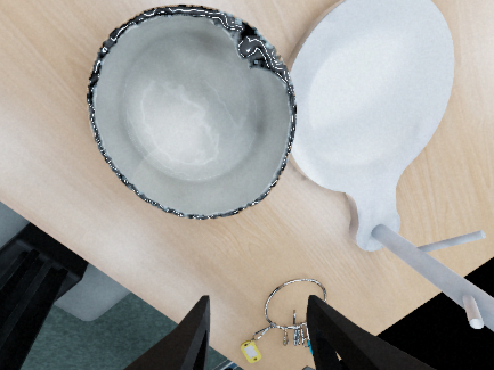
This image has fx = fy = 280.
Before the grasp: does the white bowl near (x=185, y=73) fit within a 50 mm grip aperture?
[1] Yes [2] No
2

